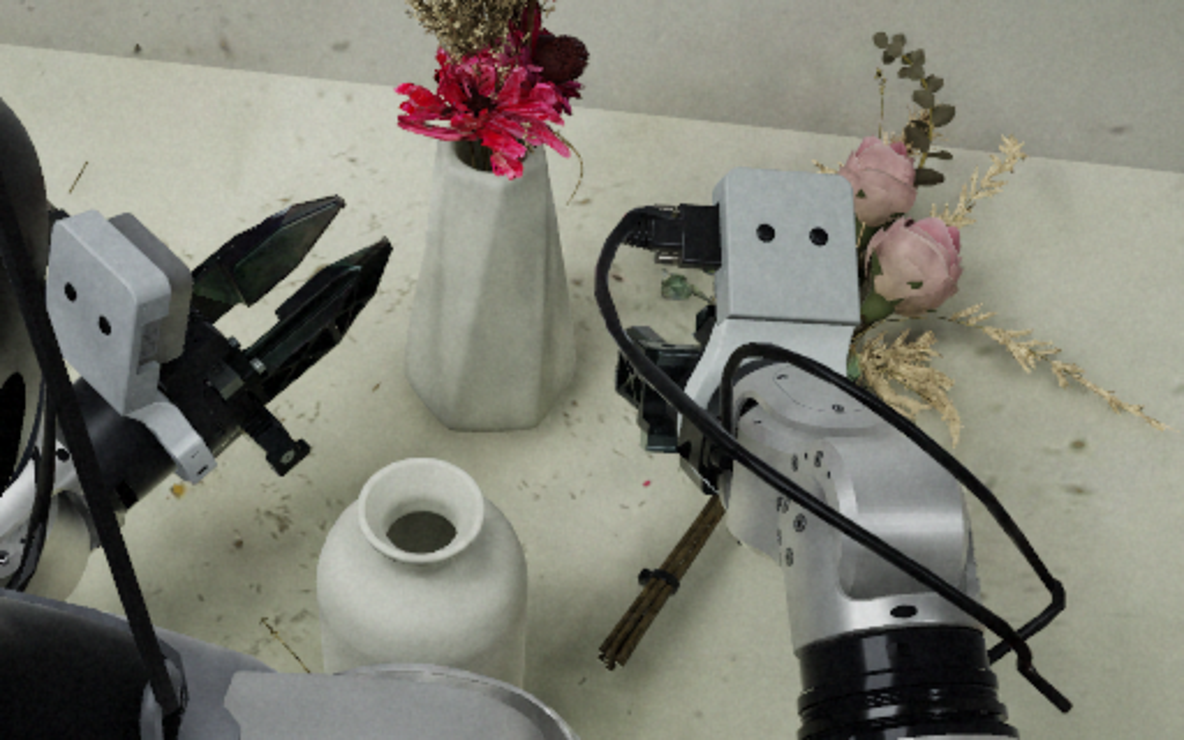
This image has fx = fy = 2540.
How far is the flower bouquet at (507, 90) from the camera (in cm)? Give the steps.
True size ≈ 7.4 cm
Edges: (393, 90), (582, 90)
Size in pixels = 582 - 393 = 189 px
Distance = focal length * true size / size in pixels = 2540 * 7.4 / 189 = 99.4 cm
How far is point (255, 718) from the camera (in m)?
0.631
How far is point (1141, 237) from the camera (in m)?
1.176
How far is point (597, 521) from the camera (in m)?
1.061
